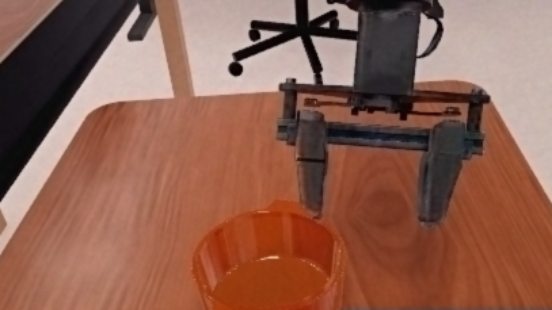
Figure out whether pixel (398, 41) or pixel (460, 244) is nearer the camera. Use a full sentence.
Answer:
From the camera's viewpoint, the closer of pixel (460, 244) and pixel (398, 41) is pixel (398, 41).
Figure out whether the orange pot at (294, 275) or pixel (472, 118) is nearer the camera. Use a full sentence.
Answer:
From the camera's viewpoint, the closer of pixel (472, 118) and the orange pot at (294, 275) is pixel (472, 118).
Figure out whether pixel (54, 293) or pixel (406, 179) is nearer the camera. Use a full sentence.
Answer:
From the camera's viewpoint, the closer of pixel (406, 179) and pixel (54, 293) is pixel (54, 293).
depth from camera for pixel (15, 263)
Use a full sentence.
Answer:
The image puts pixel (15, 263) at a depth of 395 mm.
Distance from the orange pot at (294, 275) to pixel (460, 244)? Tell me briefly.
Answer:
Straight-line distance, pixel (460, 244) to the orange pot at (294, 275): 110 mm.
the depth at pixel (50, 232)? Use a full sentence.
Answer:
Relative to the camera, pixel (50, 232) sits at a depth of 422 mm.
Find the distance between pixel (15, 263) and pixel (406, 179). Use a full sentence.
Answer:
The distance from pixel (15, 263) to pixel (406, 179) is 287 mm.
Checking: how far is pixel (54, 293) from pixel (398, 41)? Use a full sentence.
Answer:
The Euclidean distance from pixel (54, 293) to pixel (398, 41) measures 260 mm.
